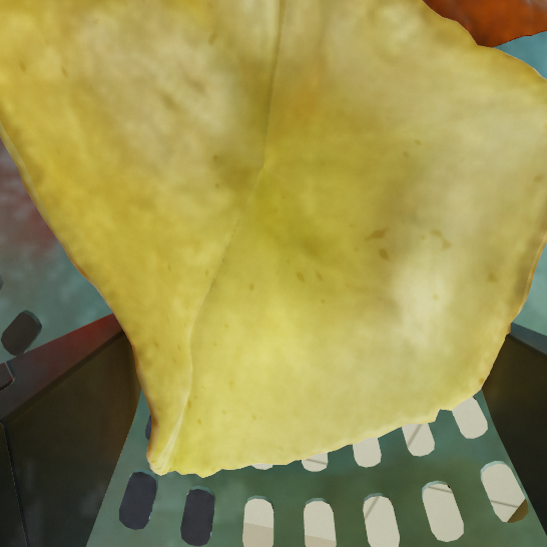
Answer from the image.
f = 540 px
From where this photo was taken, how far away is the spot at pixel 34,400? It's about 2.5 in away.
For the spot at pixel 434,362 and the spot at pixel 21,447, whose distance to the camera is larger? It would be the spot at pixel 434,362.
Estimate the camera's range to the fruit peel at 289,214. Around 4.7 in.
